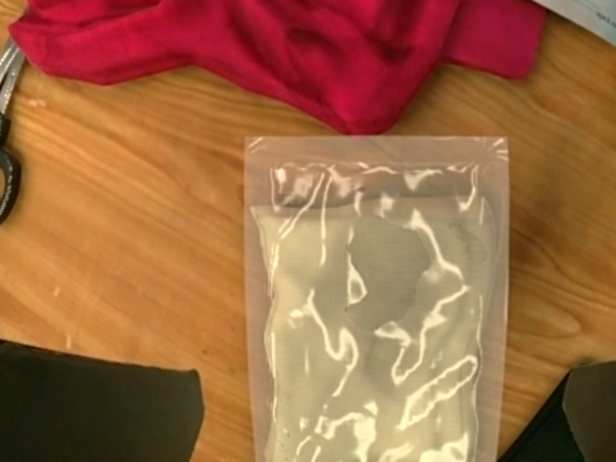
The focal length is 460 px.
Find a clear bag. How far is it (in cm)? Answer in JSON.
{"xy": [406, 346], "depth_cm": 13.3}
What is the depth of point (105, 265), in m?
0.150
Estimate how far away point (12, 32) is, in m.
0.134
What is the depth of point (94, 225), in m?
0.151
